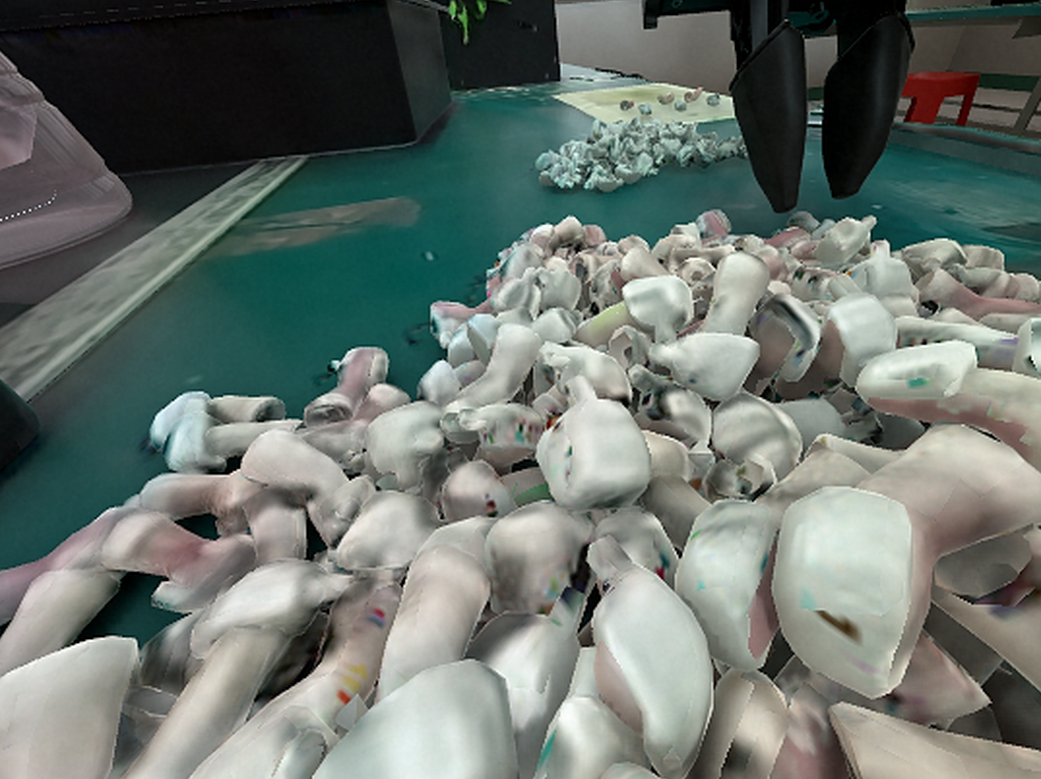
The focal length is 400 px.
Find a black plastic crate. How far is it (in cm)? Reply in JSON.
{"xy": [179, 101], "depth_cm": 29.6}
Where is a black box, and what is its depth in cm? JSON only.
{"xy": [518, 41], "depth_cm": 62.5}
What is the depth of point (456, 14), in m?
0.589
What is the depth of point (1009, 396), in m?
0.040
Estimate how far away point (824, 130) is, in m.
0.143
